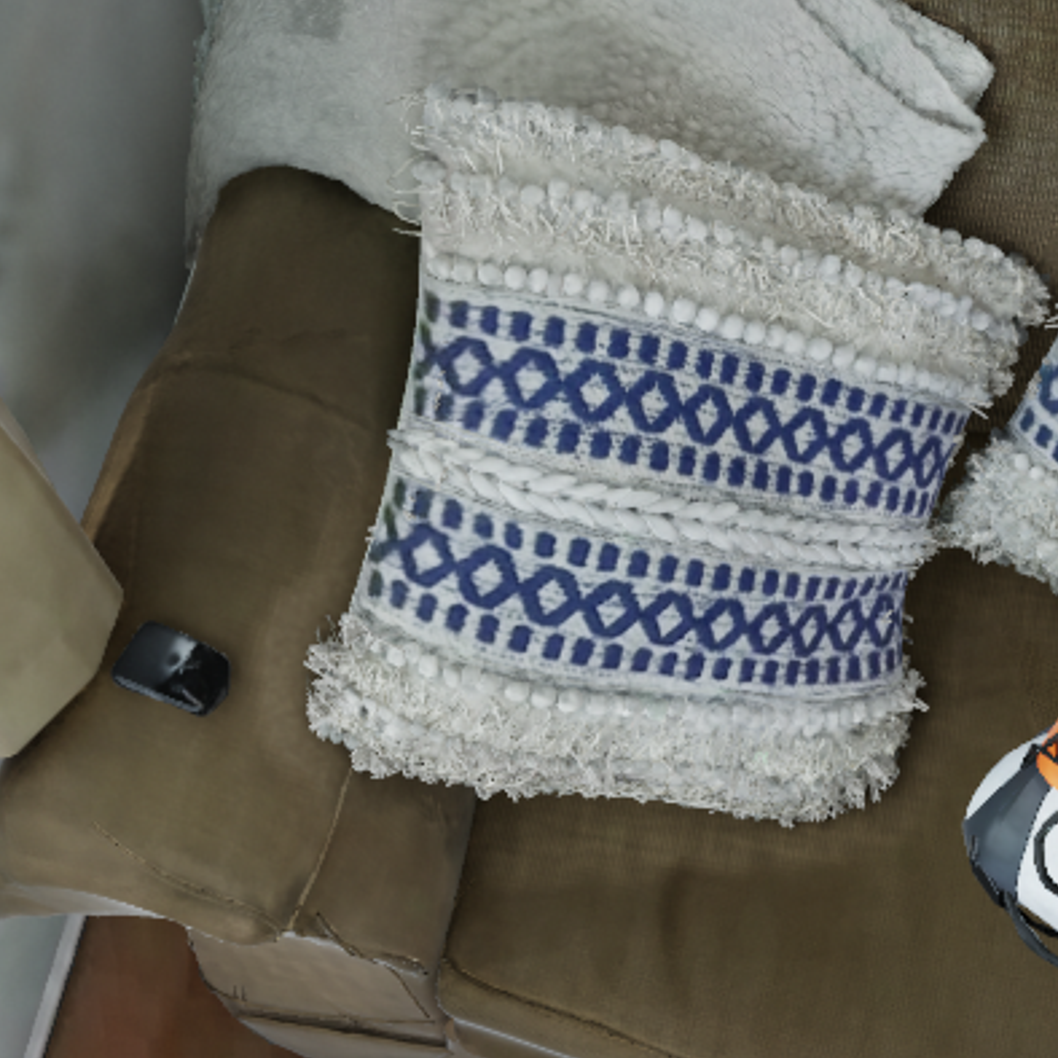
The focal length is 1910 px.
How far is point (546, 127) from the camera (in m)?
1.214
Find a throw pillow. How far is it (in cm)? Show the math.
Position in the image: (600, 565)
Opposite edges: (576, 791), (729, 161)
Span in the image = sqrt((729 - 576)**2 + (791 - 161)**2) = 648 px
Physical span ~ 43.9 cm
Distance = focal length * physical span / span in the image = 1910 * 43.9 / 648 = 129.4 cm
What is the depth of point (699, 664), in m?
1.323
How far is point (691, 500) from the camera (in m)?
1.291
